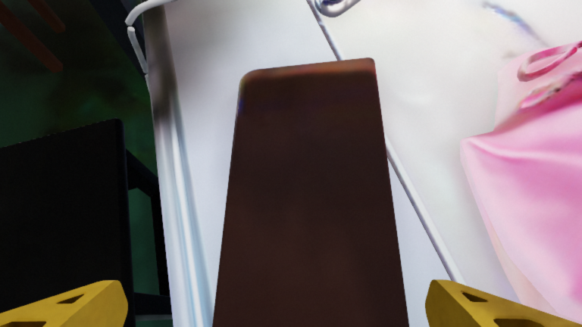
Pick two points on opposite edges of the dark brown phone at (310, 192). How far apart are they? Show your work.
Actual span ≈ 7.6 cm
Opposite edges: (227, 192), (391, 192)
Apparent span = 391 - 227 = 164 px
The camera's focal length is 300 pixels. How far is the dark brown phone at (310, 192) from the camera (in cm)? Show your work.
Depth = focal length * actual span / apparent span = 300 * 7.6 / 164 = 13.9 cm
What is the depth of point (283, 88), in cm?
16.7
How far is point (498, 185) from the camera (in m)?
0.129
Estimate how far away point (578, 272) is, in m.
0.102
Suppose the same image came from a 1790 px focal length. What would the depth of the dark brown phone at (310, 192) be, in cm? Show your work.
Depth = focal length * actual span / apparent span = 1790 * 7.6 / 164 = 83.0 cm
